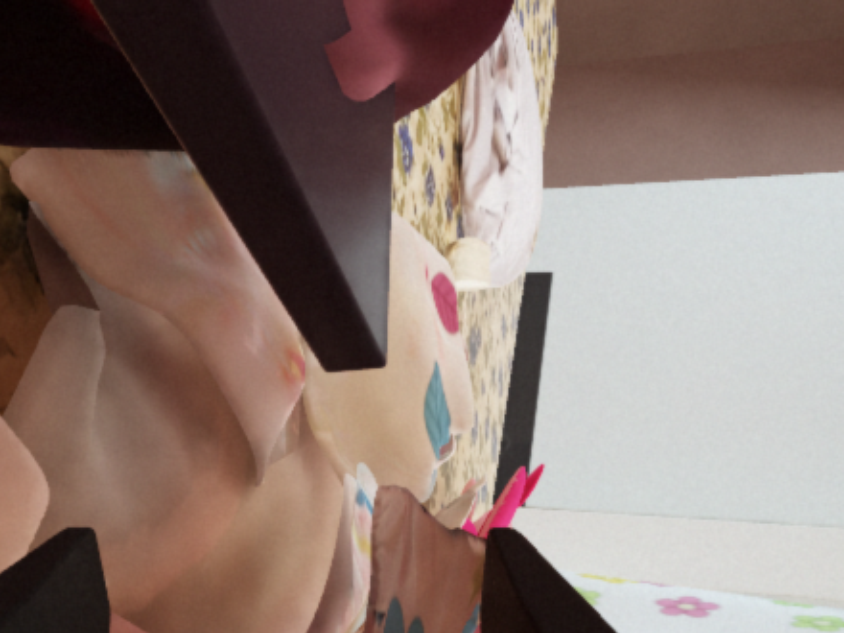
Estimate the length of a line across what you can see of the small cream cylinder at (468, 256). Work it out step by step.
Real size ≈ 3.6 cm
Opposite edges: (468, 237), (468, 291)
Apparent size = 291 - 237 = 54 px
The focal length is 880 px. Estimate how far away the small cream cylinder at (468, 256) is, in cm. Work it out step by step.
Depth = focal length · real size / apparent size = 880 · 3.6 / 54 = 58.7 cm
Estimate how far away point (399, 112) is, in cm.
21.6
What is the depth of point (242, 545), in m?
0.253
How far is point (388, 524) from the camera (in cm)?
21.7
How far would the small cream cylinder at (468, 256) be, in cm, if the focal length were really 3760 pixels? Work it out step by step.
Depth = focal length · real size / apparent size = 3760 · 3.6 / 54 = 250.7 cm
